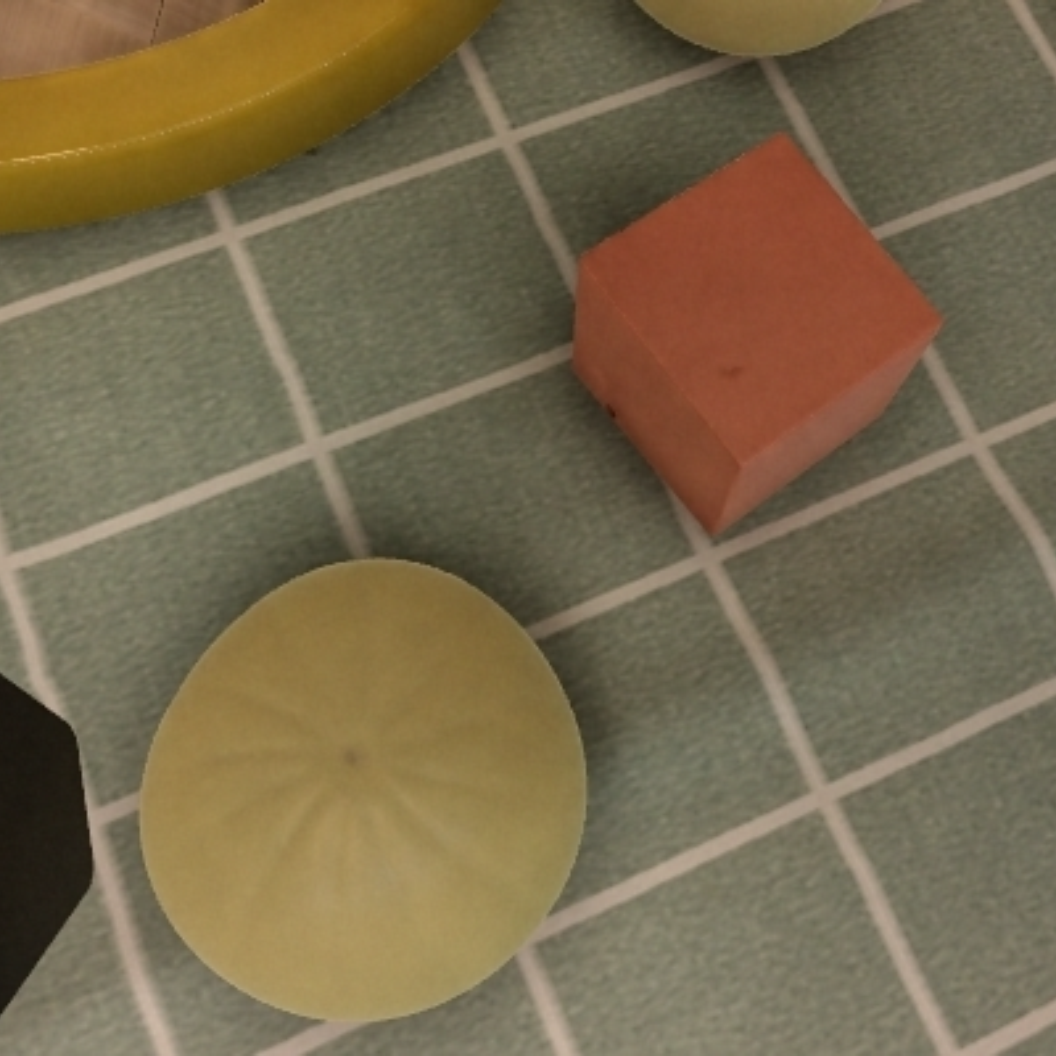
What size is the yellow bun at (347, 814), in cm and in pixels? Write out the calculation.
True size: about 5.3 cm
Opposite edges: (202, 960), (527, 635)
Size in the image = sqrt((527 - 202)^2 + (960 - 635)^2) = 460 px
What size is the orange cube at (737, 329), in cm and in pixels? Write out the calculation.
True size: about 4.6 cm
Opposite edges: (618, 427), (865, 224)
Size in the image = sqrt((865 - 618)^2 + (427 - 224)^2) = 320 px
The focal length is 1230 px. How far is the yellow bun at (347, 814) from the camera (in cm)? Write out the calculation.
Depth = focal length * true size / size in the image = 1230 * 5.3 / 460 = 14.2 cm
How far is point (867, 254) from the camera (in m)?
0.163
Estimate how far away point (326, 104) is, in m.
0.191
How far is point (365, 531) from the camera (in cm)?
18.2
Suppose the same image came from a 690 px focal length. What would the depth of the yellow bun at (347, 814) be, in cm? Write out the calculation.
Depth = focal length * true size / size in the image = 690 * 5.3 / 460 = 8.0 cm
